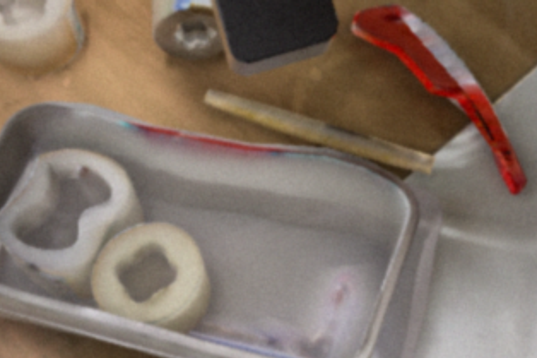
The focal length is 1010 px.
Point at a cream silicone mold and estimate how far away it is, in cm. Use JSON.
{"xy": [182, 293], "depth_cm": 56.6}
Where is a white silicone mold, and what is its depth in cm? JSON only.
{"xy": [7, 230], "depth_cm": 60.0}
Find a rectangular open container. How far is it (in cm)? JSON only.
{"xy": [334, 288], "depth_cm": 56.3}
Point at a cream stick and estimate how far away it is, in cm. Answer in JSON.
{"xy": [269, 113], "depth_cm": 65.3}
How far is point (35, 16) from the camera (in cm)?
70.2
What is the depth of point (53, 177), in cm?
62.3
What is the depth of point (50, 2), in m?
0.688
